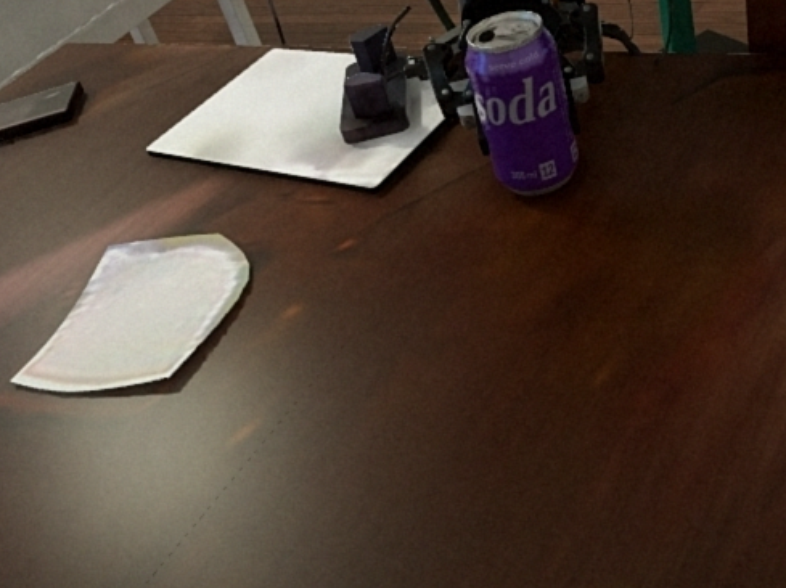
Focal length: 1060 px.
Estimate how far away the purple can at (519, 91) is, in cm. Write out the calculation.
True size ≈ 13.3 cm
Endpoints: (500, 14), (545, 192)
Size in pixels = √((545 - 500)² + (192 - 14)²) = 184 px
Depth = focal length × true size / size in pixels = 1060 × 13.3 / 184 = 76.6 cm
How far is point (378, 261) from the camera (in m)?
0.786
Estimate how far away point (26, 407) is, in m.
0.759
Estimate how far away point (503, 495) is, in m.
0.578
